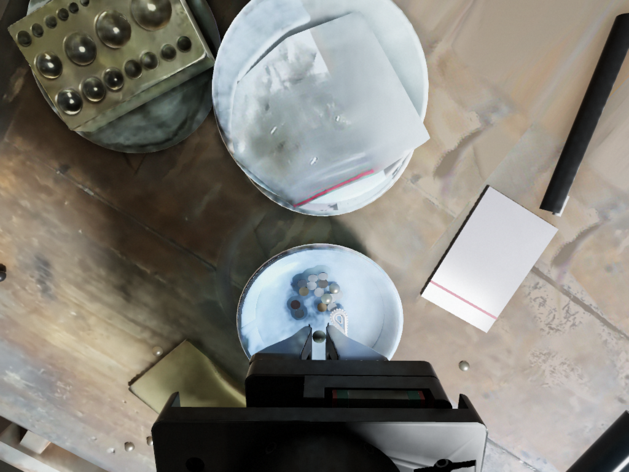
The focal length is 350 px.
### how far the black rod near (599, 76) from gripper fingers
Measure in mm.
202 mm

